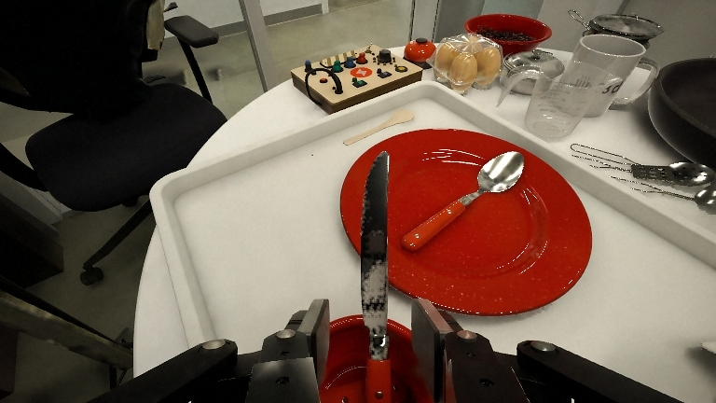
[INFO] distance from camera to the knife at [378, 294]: 180 mm
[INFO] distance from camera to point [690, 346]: 240 mm
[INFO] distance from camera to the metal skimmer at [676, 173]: 376 mm
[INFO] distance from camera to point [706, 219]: 331 mm
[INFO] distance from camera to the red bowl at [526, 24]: 621 mm
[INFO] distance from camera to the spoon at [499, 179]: 364 mm
